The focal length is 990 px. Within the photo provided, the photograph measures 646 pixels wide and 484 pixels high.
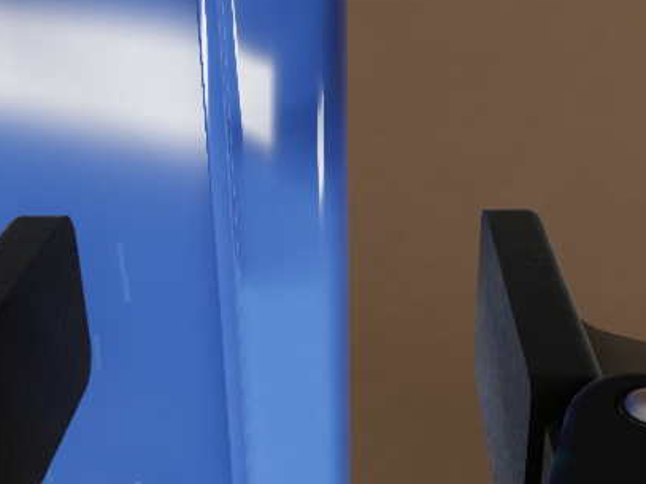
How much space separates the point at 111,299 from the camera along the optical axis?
0.17 meters

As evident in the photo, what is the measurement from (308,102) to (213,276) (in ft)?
0.17

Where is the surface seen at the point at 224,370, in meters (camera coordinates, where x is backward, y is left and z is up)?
(-0.166, 0.016, -0.021)

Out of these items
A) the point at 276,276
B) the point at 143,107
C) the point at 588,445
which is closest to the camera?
the point at 588,445

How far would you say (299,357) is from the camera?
0.427ft

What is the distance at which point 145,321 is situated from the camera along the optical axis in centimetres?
16.7

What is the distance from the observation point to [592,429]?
0.07 metres

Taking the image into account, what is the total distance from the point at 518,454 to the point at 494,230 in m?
0.03

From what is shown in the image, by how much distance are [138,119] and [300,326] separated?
1.76 inches

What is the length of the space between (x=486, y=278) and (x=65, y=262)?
4.6 centimetres

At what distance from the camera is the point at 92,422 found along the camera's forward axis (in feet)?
0.59

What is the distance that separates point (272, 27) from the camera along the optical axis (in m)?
0.11

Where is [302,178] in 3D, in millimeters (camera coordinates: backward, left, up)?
(-119, 2, 8)

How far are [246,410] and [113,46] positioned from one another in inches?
2.22

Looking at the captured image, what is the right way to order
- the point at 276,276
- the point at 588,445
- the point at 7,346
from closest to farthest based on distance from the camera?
the point at 588,445
the point at 7,346
the point at 276,276

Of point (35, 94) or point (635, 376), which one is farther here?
point (35, 94)

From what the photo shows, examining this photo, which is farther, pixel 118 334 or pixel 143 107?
pixel 118 334

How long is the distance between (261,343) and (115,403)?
0.06m

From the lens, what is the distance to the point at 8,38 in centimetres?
15.2

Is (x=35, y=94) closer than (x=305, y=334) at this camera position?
No

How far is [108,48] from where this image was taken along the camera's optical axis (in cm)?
14.7

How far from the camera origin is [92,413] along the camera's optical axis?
179 mm

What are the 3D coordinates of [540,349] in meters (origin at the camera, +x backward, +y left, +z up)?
(-0.080, -0.018, -0.009)
